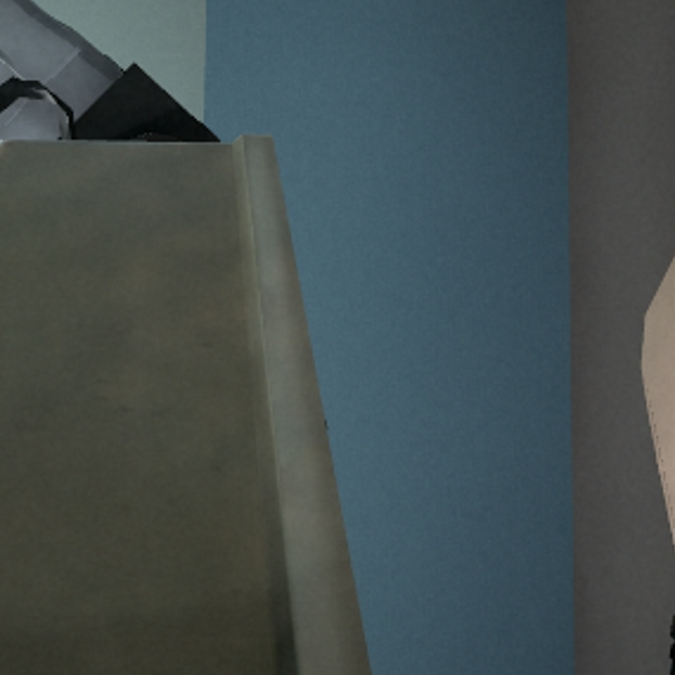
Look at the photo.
How far to the left or right of where the gripper is pointing is pixel [20, 306]? [inches]
1 inch to the left
Report the distance pixel [20, 306] lies ahead of the fingertips along the gripper's heading. [inches]
4 inches
Is the fingertip distance to pixel [152, 249] shorter than 9.4 inches?
Yes
